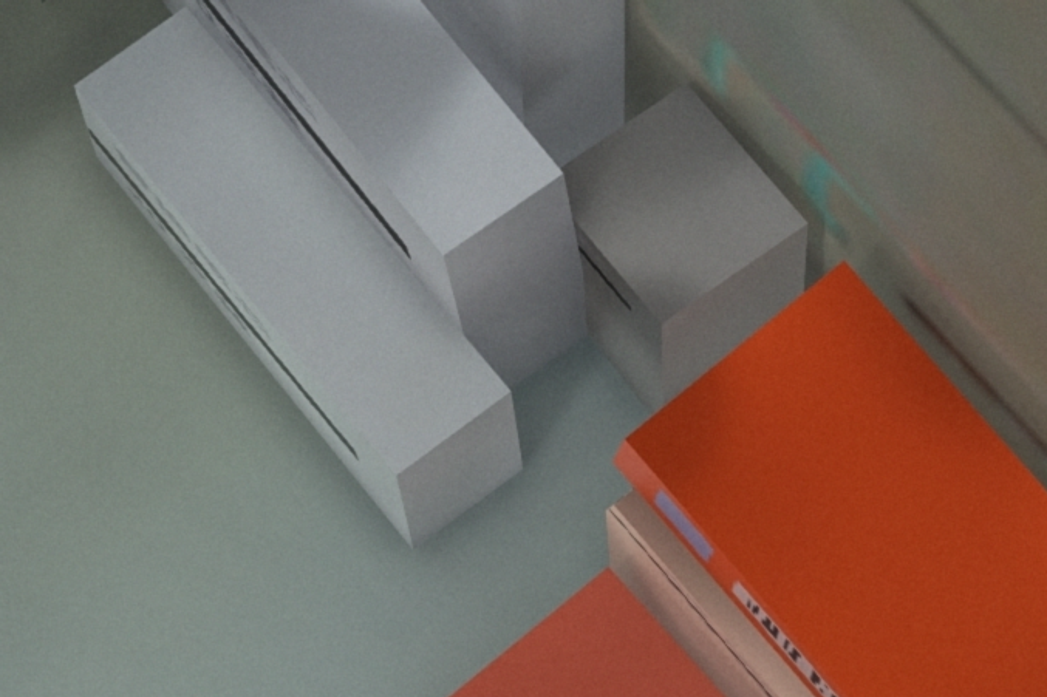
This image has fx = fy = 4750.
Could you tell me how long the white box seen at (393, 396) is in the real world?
Roughly 13.2 cm.

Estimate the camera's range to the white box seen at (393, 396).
Depth: 105.9 cm.

